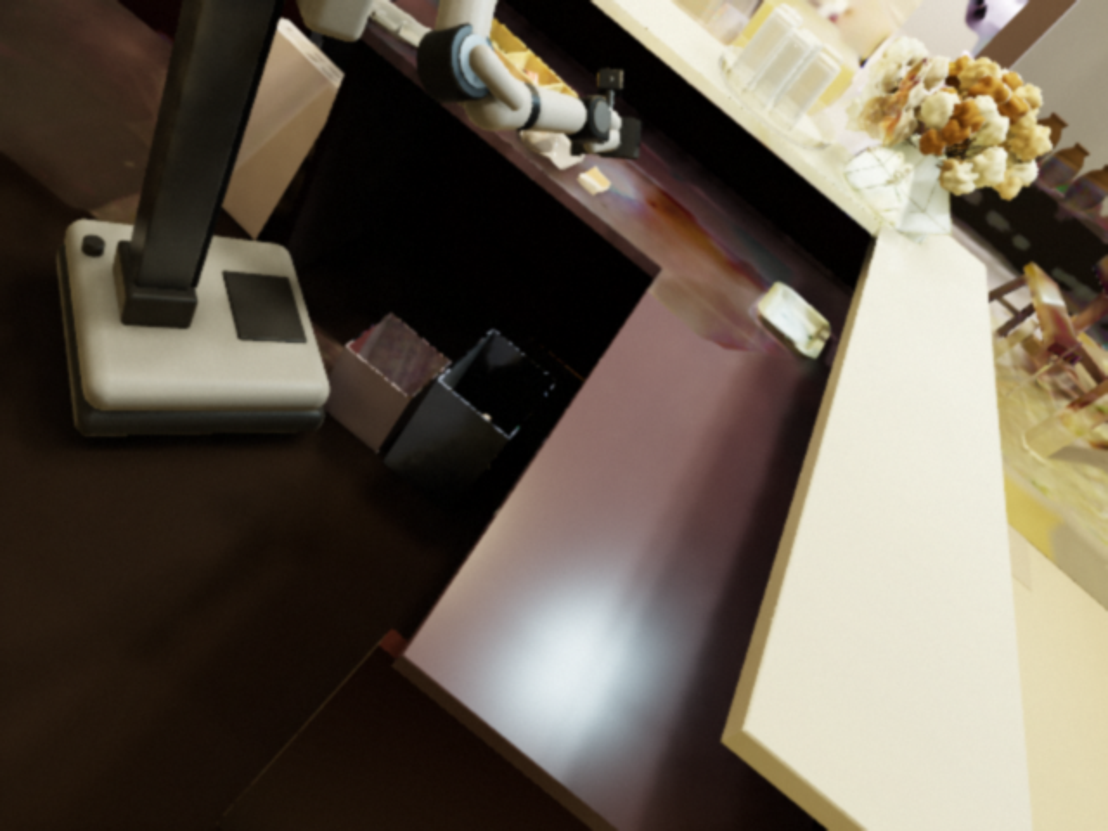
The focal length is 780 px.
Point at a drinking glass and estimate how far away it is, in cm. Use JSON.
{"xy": [778, 71], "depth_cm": 165.4}
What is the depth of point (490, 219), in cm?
236.2
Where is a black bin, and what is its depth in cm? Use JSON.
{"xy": [478, 385], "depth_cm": 202.7}
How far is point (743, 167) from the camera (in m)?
2.005
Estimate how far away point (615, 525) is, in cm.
106.6
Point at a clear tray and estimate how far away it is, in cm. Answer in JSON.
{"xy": [819, 132], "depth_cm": 185.8}
